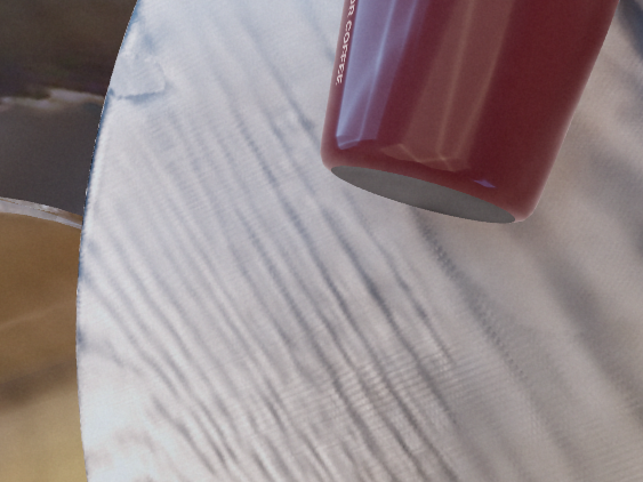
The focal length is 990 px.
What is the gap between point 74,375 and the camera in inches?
25.40

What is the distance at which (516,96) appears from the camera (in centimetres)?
24.6

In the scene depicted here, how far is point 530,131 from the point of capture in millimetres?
250

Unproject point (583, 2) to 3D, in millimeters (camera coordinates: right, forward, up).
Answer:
(66, 250, 60)

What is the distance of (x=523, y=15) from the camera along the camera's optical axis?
0.243m

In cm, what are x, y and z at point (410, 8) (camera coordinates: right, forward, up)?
(2.2, 24.7, 5.8)

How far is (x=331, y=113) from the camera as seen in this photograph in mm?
265

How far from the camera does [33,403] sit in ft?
2.138

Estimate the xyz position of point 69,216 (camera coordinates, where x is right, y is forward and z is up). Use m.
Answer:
(-0.139, 0.542, 0.014)

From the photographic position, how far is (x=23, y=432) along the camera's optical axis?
2.143ft

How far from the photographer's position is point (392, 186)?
274mm

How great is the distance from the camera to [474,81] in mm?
243
